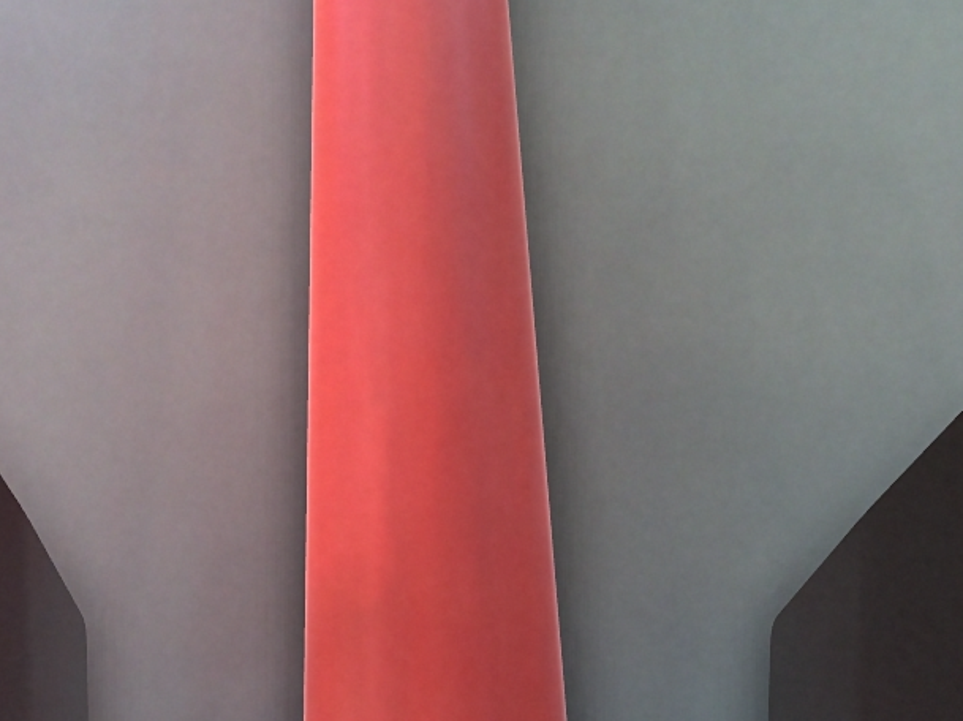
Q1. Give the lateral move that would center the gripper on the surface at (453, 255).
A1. Something like 0.1 inches right.

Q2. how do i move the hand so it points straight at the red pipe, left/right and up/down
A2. Correction is 0.1 inches left and 0.9 inches up.

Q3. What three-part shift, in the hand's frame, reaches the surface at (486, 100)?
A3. 0.3 inches right, 1.8 inches up and 0.8 inches forward from the fingertips.

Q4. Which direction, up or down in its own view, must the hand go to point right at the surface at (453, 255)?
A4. I'd say up.

